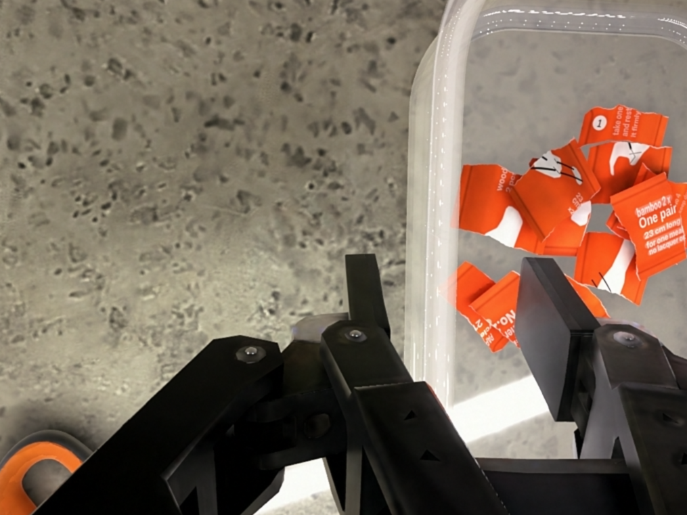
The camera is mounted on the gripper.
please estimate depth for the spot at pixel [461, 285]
roughly 20.7 cm
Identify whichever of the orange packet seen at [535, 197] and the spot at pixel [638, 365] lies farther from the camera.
the orange packet seen at [535, 197]
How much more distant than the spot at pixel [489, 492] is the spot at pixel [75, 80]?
roughly 10.2 cm
